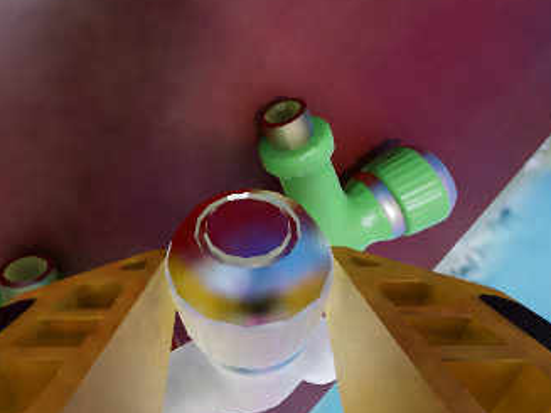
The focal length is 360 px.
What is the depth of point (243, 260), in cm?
7.2
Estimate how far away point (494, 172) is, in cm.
23.4
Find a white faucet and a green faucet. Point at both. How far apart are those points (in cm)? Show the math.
White faucet: pixel (233, 272), depth ≈ 7.0 cm
Green faucet: pixel (295, 139), depth ≈ 12.9 cm
Difference across the image ≈ 4.2 cm
Depth difference = 12.9 − 7.0 = 5.9 cm
Distance = √(difference across the image² + depth difference²) = √(4.2² + 5.9²) = 7.2 cm
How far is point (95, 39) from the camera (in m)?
0.111
